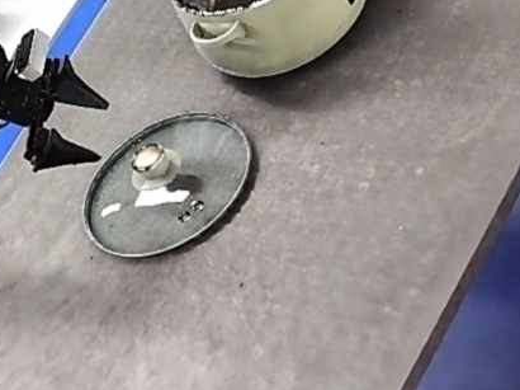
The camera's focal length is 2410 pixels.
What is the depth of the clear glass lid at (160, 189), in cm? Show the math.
Real size ≈ 23.5 cm
Endpoints: (90, 237), (245, 133)
Size in the image = √((245 - 90)² + (237 - 133)²) = 187 px
Distance from the camera = focal length · real size / size in the image = 2410 · 23.5 / 187 = 302.9 cm
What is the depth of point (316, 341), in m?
2.757
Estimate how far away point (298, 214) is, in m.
2.911
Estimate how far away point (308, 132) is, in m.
3.001
